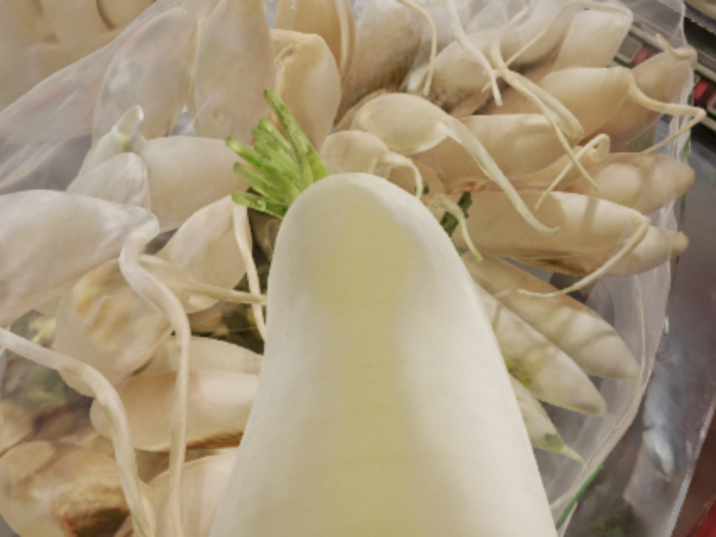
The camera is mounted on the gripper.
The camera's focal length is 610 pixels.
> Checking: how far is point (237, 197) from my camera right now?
around 18.9 cm
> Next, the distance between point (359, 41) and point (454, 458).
around 46.7 cm
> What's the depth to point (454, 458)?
around 7.7 cm
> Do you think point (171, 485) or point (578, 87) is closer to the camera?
point (171, 485)
